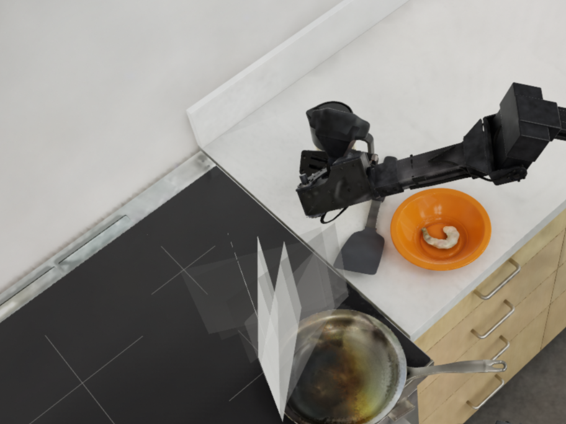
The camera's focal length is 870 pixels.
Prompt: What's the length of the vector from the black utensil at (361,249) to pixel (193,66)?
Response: 0.46 metres.

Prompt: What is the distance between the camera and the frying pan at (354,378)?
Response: 1.39 metres.

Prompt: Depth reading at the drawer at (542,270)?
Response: 1.78 metres.

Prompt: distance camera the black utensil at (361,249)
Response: 1.52 metres.

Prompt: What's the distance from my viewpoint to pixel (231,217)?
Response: 1.62 metres.

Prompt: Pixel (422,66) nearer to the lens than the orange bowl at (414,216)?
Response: No.

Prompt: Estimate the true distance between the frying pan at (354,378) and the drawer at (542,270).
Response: 0.59 metres.

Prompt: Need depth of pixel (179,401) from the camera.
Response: 1.42 metres.

